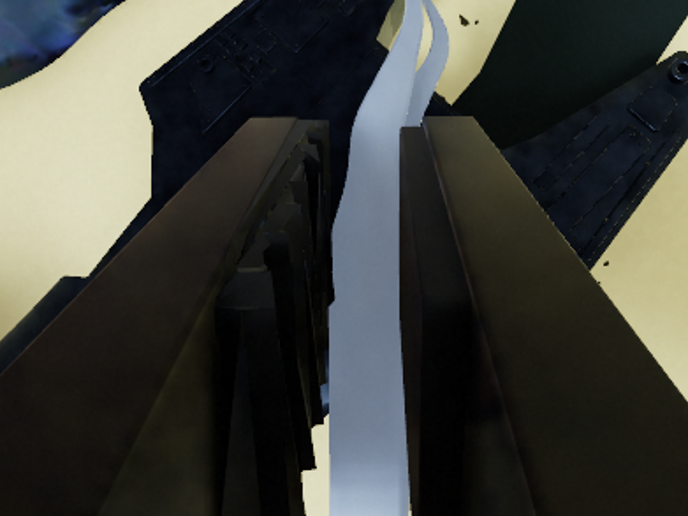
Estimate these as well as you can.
Is the spot at pixel (317, 18) farther from the camera than the spot at pixel (511, 101), or is it the other way around? Answer in a sentence.
Answer: The more distant is the spot at pixel (511, 101).
Which has the larger depth value, the spot at pixel (632, 57) or the spot at pixel (271, 435)? Answer in a sentence.
Answer: It would be the spot at pixel (632, 57).
Checking: how far is the spot at pixel (493, 159) from my camera right now in millimeters? Tell me briefly.
Answer: Estimated at 60 millimetres.
Of the spot at pixel (468, 506) and the spot at pixel (340, 175), which sits deeper in the scene? Answer in a sentence.
Answer: The farther one is the spot at pixel (340, 175).
